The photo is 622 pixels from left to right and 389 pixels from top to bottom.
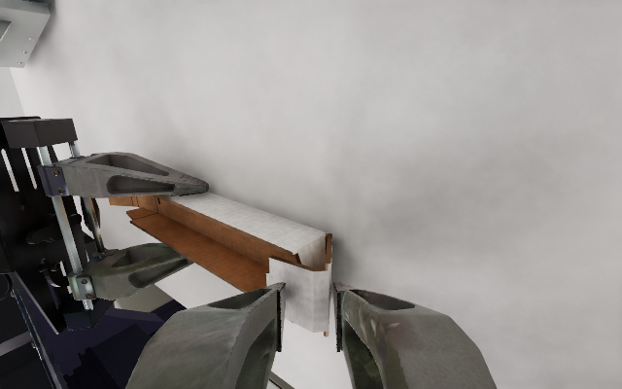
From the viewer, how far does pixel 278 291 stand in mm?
114

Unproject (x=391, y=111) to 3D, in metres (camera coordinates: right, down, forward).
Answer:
(0.032, -0.033, 0.115)

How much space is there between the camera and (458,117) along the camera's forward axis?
10.1cm

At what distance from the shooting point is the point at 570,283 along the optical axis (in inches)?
3.70

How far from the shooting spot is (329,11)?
0.119m

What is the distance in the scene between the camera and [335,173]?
0.457 ft

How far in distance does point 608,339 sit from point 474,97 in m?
0.089

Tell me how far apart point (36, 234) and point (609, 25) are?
0.284 metres

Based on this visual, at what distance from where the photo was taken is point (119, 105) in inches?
10.66

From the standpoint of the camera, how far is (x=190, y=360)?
61mm

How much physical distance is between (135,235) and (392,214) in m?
0.326

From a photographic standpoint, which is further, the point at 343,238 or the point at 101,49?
the point at 101,49

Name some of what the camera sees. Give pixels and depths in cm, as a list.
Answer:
- tray (211, 226): 21.9 cm

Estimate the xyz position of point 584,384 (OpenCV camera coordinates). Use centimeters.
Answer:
(9.5, 6.6, 9.9)

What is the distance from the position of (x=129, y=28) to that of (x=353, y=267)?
9.59 inches

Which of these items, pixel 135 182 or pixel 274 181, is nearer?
pixel 274 181

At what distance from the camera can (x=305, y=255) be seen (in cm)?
13.6

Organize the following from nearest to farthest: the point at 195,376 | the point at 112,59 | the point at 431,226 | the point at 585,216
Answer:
the point at 195,376 < the point at 585,216 < the point at 431,226 < the point at 112,59
